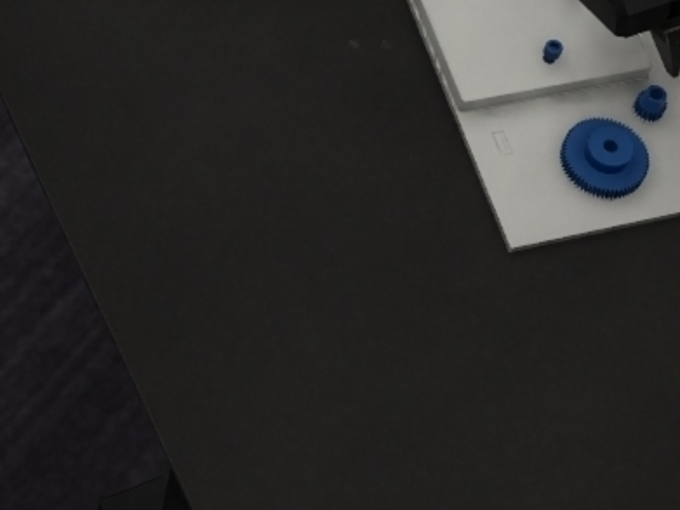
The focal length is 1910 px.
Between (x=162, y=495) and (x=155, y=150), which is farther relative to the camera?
(x=162, y=495)

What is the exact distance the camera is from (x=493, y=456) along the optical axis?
1220 millimetres

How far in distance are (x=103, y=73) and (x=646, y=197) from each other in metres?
0.387

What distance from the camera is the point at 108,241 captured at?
4.114ft

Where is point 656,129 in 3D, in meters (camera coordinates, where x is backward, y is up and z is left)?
(-1.361, 0.090, -0.227)

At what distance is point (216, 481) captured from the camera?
1.183 metres

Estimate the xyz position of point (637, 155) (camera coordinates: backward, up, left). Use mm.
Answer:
(-1334, 70, -209)

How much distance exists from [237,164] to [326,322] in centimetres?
13.1

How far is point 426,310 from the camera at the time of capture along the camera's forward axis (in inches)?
49.81

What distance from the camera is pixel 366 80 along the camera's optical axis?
1.350m

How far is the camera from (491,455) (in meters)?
1.220

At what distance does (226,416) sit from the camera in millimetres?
1205

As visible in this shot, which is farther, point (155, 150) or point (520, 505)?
point (155, 150)

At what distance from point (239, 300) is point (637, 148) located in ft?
1.009

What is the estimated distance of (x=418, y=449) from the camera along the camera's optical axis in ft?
3.984

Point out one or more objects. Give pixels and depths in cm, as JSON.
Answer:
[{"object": "large blue round gear", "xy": [623, 161], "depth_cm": 131.7}]

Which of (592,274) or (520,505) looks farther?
(592,274)

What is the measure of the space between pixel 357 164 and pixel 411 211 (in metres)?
0.051
